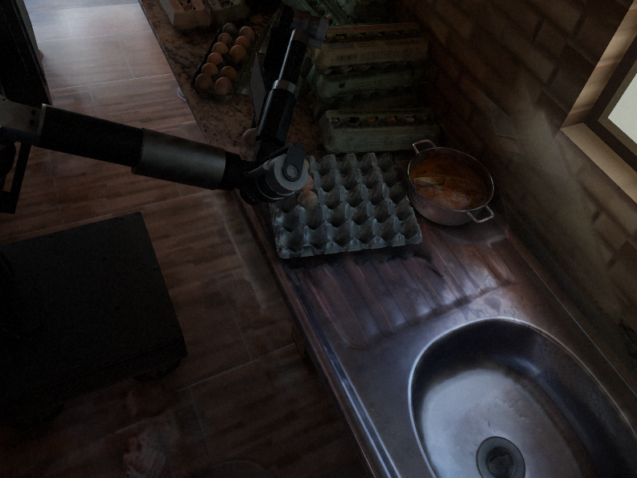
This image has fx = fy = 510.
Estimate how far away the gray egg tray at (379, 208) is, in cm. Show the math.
Actual span ≈ 30.7 cm
Edge pixels: (269, 210), (407, 194)
Span in pixels = √((407 − 269)² + (210 − 194)²) = 139 px
Distance from the camera = focal length × actual span ÷ span in pixels = 510 × 30.7 ÷ 139 = 112.6 cm
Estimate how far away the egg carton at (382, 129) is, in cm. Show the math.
Actual span ≈ 29.3 cm
Edge pixels: (320, 133), (438, 126)
Span in pixels = √((438 − 320)² + (133 − 126)²) = 118 px
Distance from the camera = focal length × actual span ÷ span in pixels = 510 × 29.3 ÷ 118 = 126.6 cm
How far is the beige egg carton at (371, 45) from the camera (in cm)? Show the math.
Actual span ≈ 29.5 cm
Edge pixels: (308, 52), (427, 40)
Span in pixels = √((427 − 308)² + (52 − 40)²) = 120 px
Distance from the camera = focal length × actual span ÷ span in pixels = 510 × 29.5 ÷ 120 = 125.4 cm
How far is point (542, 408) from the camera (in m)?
1.05
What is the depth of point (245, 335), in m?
1.91
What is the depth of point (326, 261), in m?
1.03
